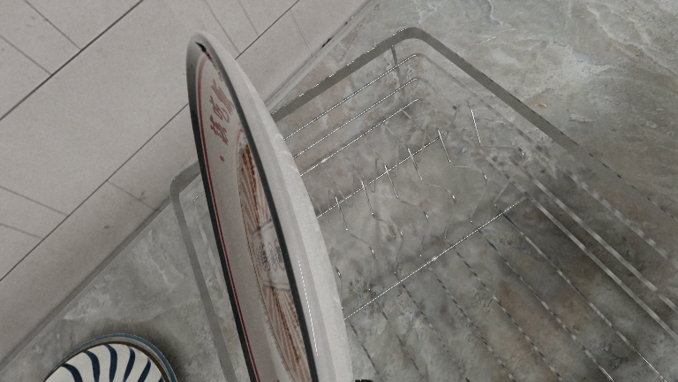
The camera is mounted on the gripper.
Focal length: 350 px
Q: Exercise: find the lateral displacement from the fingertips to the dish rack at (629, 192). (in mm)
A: right 199
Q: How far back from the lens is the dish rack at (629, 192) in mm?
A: 240
